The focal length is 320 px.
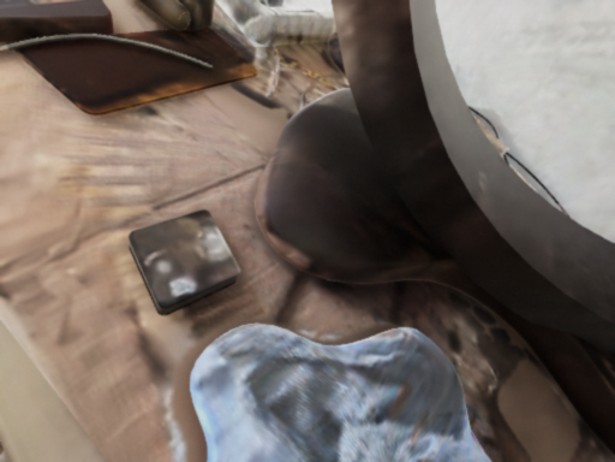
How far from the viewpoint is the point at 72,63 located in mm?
221

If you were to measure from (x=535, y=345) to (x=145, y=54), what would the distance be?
38.4 centimetres

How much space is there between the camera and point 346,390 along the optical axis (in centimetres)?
14.6

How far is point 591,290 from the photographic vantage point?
22.1 centimetres

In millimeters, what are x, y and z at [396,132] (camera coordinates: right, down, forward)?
(51, -55, 178)

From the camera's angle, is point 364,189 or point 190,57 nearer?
point 364,189

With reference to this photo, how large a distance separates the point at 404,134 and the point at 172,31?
0.234m

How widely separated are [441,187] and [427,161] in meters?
0.019

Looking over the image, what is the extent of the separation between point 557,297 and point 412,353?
118mm

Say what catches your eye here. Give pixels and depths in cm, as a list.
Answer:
- small black box [174, 258]: 17.2 cm
- cable [34, 40]: 21.3 cm

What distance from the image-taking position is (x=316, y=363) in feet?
0.508

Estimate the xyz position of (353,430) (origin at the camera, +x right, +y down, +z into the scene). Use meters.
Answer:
(0.021, 0.089, 0.142)

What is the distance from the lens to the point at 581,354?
22.8 cm

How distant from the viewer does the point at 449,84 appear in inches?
8.03

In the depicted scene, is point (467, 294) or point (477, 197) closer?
point (477, 197)

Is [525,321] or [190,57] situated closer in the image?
[525,321]

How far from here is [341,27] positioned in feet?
0.509

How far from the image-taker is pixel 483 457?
0.157 metres
